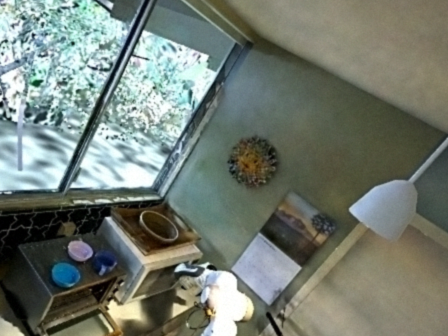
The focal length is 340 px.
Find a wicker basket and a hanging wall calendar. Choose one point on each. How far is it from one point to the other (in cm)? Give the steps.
Wicker basket: at (157, 230), depth ≈ 202.5 cm
Hanging wall calendar: at (277, 252), depth ≈ 193.6 cm
Difference in the image plane ≈ 69.8 cm
Depth difference = 202.5 - 193.6 = 8.9 cm
Distance = √(difference in the image plane² + depth difference²) = √(69.8² + 8.9²) = 70.4 cm
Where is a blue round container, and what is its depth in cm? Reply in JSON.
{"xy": [104, 259], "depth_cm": 163.0}
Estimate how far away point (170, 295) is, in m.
2.10
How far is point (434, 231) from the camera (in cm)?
152.1
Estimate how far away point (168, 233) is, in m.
2.05
